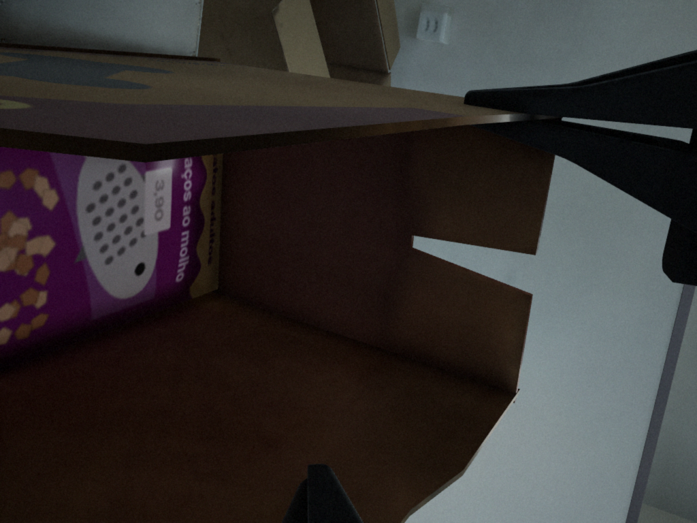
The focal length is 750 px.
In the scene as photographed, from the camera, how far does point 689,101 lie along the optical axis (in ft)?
0.614

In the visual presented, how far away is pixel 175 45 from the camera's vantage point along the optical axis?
0.944 feet

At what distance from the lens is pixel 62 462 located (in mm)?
199

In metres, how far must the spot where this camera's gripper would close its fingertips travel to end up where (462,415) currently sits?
0.146

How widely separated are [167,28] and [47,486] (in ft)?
0.561

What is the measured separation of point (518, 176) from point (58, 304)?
0.159m

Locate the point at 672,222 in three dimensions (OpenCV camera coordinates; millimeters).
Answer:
(109, -13, 253)

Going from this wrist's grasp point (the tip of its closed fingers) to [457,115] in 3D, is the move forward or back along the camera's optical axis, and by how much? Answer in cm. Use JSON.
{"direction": "forward", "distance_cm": 6.1}

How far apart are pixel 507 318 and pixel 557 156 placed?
1.608 meters

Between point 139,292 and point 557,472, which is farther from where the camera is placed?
point 557,472

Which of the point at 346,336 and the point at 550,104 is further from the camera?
the point at 346,336

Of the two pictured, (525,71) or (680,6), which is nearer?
(680,6)

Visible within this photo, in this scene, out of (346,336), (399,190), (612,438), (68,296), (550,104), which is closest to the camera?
(550,104)

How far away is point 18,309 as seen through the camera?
23.7 cm

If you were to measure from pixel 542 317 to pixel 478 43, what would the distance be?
69.0 cm

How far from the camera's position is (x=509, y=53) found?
182.0cm

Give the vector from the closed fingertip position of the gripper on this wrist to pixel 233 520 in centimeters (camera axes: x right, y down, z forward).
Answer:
(-2.3, 2.7, 7.2)

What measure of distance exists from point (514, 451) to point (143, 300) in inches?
69.37

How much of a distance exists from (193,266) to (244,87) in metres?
0.143

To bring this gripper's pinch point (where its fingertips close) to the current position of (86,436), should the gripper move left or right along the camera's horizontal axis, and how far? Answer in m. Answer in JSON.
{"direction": "left", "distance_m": 0.068}

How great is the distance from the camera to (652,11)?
1.659 m

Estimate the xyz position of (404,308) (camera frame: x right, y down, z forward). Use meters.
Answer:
(0.021, 0.018, 0.286)

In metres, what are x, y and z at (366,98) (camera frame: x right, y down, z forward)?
(0.005, -0.042, 0.193)

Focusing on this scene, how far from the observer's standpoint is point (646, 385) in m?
1.743

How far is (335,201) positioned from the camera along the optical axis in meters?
0.290

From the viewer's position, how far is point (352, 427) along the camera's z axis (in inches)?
9.22

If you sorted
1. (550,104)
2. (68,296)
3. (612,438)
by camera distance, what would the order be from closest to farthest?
(550,104) → (68,296) → (612,438)
